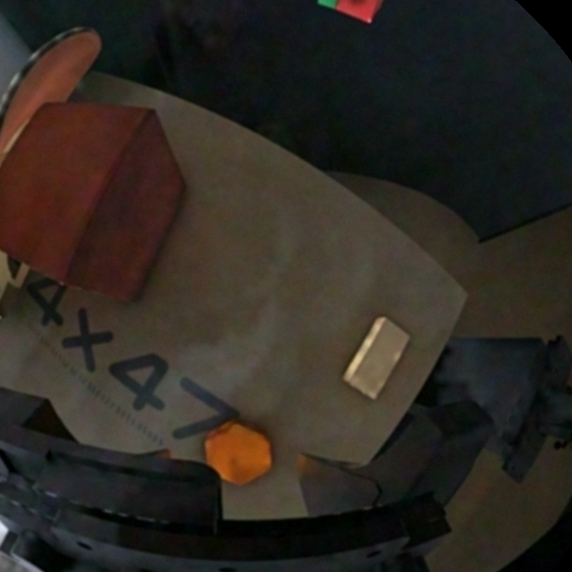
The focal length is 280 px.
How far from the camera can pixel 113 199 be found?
0.12 metres

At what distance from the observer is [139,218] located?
156 mm

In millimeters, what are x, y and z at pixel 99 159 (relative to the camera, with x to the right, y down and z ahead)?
(-93, -68, 111)

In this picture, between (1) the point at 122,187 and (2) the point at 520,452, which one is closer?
(1) the point at 122,187

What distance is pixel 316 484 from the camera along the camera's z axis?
105 mm

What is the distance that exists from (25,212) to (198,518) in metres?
0.17

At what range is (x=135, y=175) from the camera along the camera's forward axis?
0.433 feet

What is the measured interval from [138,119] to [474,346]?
1.673ft

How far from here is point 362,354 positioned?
20.5 cm

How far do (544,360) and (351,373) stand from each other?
314 millimetres

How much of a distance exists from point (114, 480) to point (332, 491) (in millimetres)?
90

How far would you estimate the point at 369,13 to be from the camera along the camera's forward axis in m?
0.09

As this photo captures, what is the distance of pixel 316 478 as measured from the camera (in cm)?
10.7

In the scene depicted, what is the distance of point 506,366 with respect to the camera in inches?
11.65

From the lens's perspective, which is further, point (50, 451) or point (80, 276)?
point (80, 276)

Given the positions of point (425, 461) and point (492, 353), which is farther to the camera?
point (492, 353)

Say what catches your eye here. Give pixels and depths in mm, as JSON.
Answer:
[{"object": "orange hexagonal block", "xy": [238, 457], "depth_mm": 176}, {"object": "red box", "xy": [81, 196], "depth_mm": 107}, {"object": "light rectangular block", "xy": [379, 358], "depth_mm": 203}]

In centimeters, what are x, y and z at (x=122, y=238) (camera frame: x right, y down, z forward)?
(-9.6, -3.0, 14.4)
